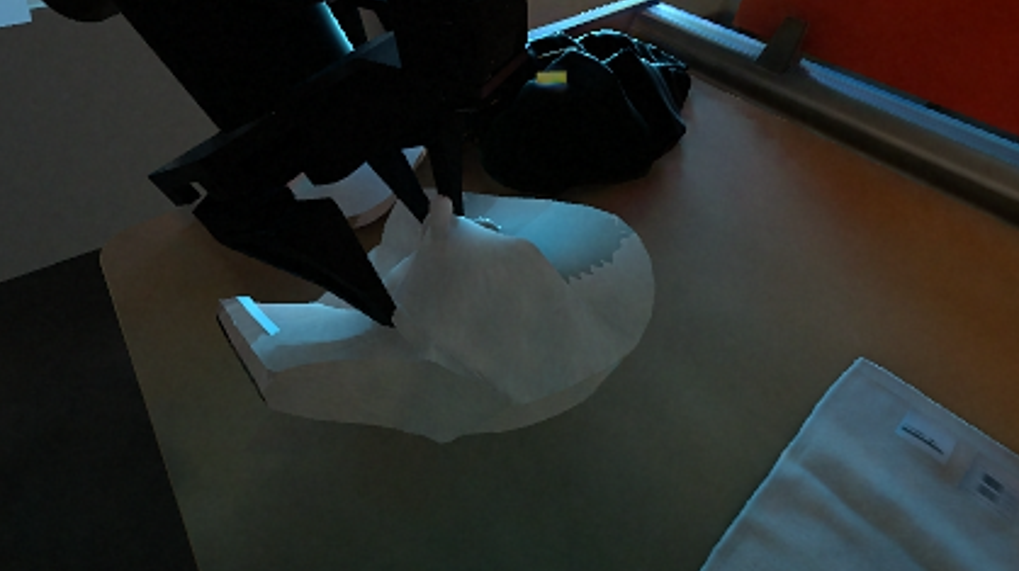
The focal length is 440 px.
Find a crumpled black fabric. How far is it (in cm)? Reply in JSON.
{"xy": [572, 103], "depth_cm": 53.8}
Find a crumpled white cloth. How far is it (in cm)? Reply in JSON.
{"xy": [492, 336], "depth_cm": 17.8}
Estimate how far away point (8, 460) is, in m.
1.030
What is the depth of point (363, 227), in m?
0.535
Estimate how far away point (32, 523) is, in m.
0.950
